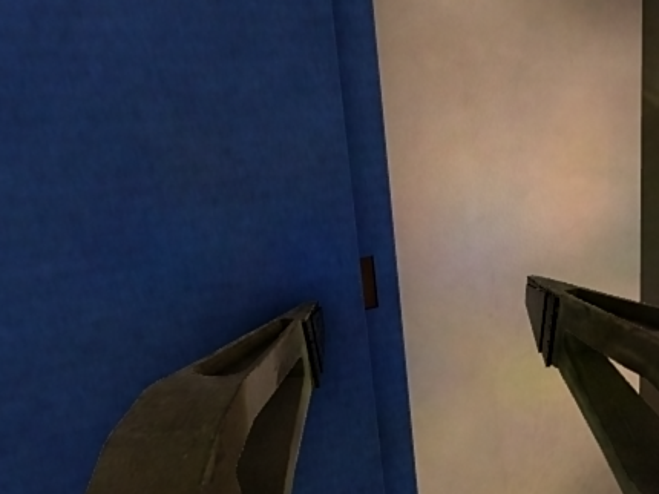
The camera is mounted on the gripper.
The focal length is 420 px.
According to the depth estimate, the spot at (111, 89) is 120 mm from the camera.
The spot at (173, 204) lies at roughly 127 mm from the camera.
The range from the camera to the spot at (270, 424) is 116 mm.
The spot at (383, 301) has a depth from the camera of 150 mm.
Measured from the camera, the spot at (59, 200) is 121 mm away.
